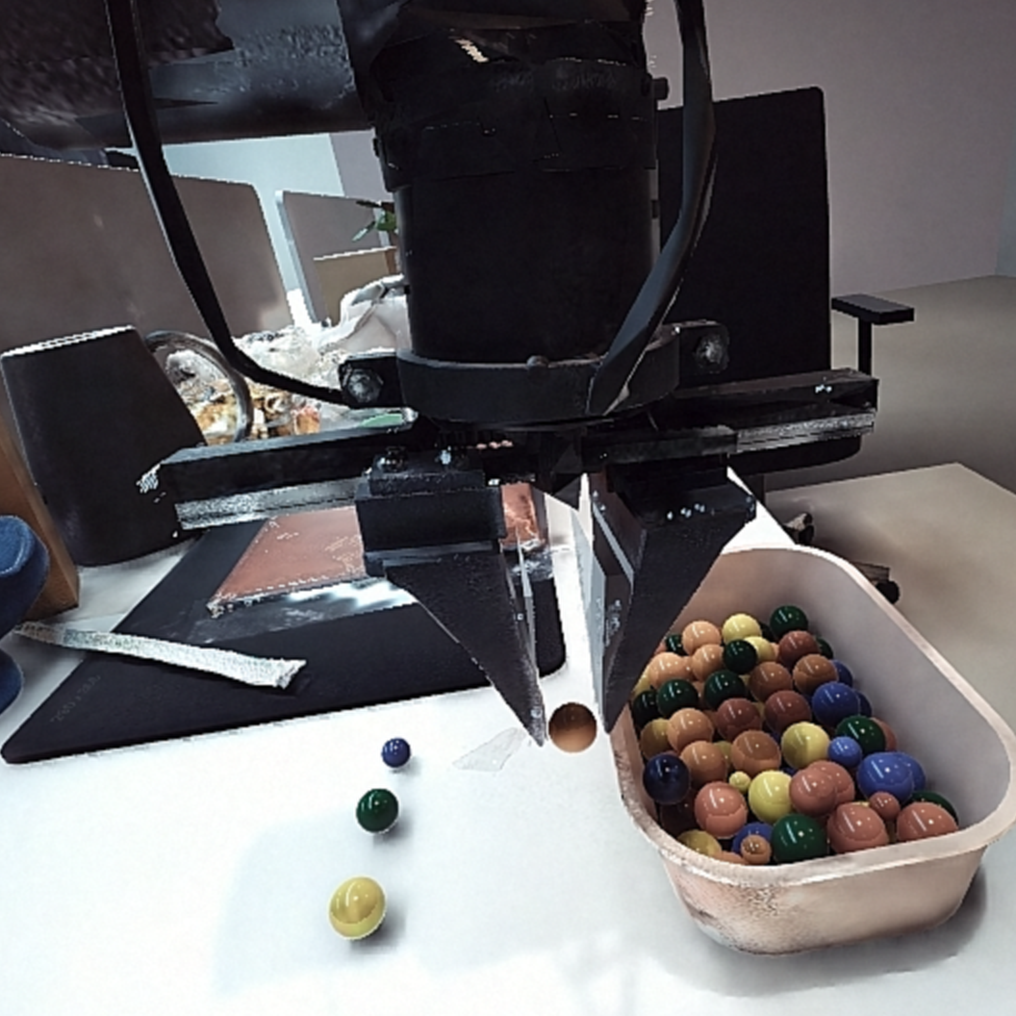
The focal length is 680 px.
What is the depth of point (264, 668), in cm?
35.3
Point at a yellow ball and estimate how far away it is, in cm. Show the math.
Pixel: (345, 909)
Edges: (337, 887), (376, 927)
Size in the image = √((376 - 337)² + (927 - 887)²) = 56 px
Physical size ≈ 1.8 cm
Distance from the camera = focal length × physical size / size in the image = 680 × 1.8 / 56 = 21.9 cm
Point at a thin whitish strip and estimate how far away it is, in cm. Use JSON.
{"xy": [235, 660], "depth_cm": 36.1}
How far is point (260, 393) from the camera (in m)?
0.760
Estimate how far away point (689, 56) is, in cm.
12.5
